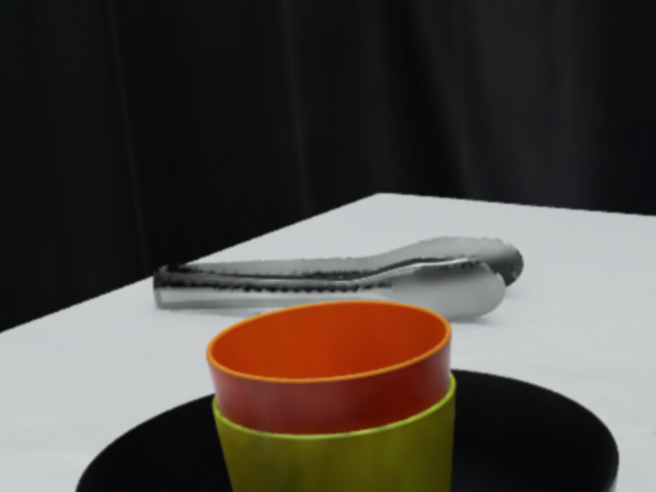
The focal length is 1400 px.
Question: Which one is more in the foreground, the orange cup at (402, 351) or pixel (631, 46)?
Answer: Should be the orange cup at (402, 351).

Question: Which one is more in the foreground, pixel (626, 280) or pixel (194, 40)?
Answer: Should be pixel (626, 280).

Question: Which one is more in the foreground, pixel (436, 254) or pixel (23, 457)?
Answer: Should be pixel (23, 457).

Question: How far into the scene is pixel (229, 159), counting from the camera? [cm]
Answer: 156.0 centimeters or so.

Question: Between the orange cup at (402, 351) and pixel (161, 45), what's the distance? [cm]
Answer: Approximately 116.5 centimeters.

